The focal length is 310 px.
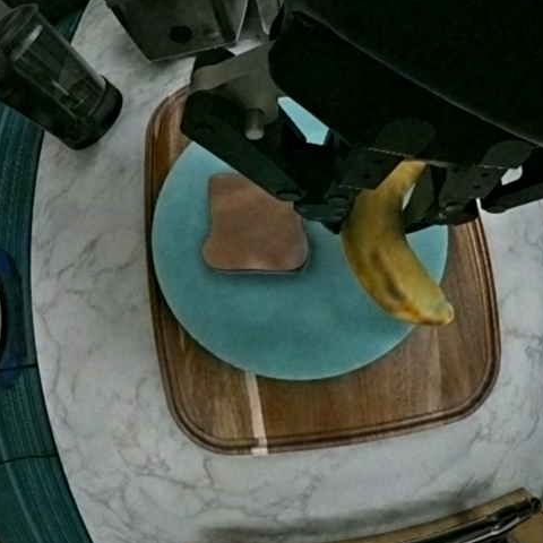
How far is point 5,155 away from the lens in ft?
1.31

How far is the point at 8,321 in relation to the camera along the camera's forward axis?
318mm

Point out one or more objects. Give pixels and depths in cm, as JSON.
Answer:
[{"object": "coffee press", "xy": [49, 61], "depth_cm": 20.9}]

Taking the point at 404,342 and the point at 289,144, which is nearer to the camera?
the point at 289,144

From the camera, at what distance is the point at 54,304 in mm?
312

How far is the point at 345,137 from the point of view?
76mm

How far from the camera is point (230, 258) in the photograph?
0.25 metres

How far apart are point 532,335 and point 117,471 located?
0.48m

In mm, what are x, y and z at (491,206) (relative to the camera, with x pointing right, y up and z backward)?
(86, 28, -99)

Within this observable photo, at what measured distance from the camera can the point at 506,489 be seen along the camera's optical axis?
8.29 inches

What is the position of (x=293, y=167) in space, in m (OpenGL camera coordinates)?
(0.008, 0.037, -0.107)

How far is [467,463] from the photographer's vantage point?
0.23 m

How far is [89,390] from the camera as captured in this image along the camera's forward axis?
29.0 centimetres

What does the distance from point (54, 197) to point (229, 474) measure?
397 millimetres

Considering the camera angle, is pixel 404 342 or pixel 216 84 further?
pixel 404 342

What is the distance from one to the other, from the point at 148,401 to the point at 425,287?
27.4 centimetres

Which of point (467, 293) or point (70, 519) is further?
point (70, 519)

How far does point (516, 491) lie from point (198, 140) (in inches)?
16.59
